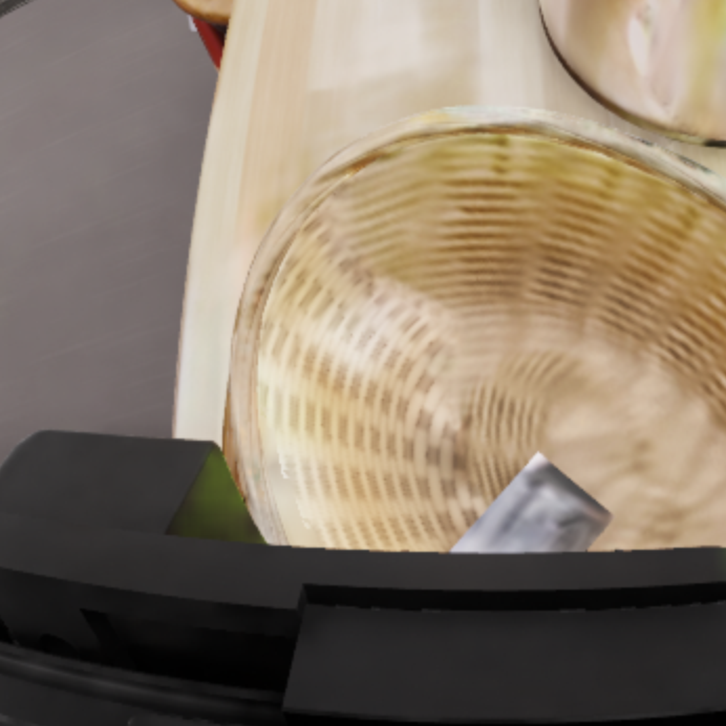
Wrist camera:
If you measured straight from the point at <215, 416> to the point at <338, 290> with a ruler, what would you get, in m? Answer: Roughly 0.095 m.
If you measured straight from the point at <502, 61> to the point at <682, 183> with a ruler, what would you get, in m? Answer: Roughly 0.147 m.
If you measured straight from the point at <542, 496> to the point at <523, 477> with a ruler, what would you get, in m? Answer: Roughly 0.008 m.
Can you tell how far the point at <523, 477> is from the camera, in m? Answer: Roughly 0.201 m.
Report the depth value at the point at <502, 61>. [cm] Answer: Close to 27.9 cm.
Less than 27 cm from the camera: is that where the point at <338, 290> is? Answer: Yes
